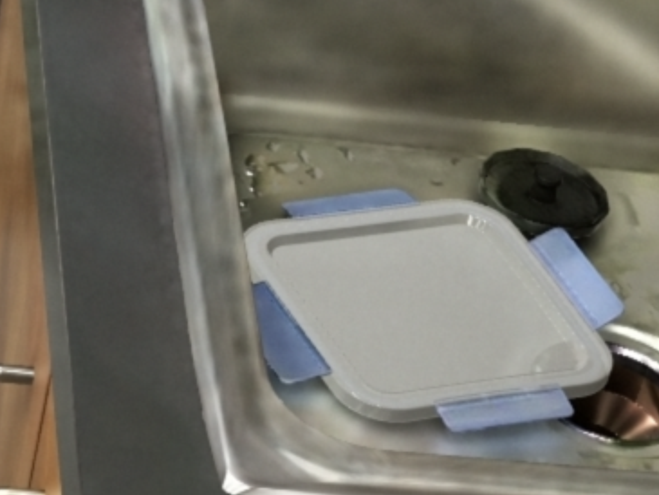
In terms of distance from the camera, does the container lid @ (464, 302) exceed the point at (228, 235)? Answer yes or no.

Yes.

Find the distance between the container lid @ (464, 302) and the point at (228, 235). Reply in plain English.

The actual distance between the container lid @ (464, 302) and the point at (228, 235) is close to 25 cm.

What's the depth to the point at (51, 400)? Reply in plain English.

From where the picture was taken, the point at (51, 400) is about 157 cm away.

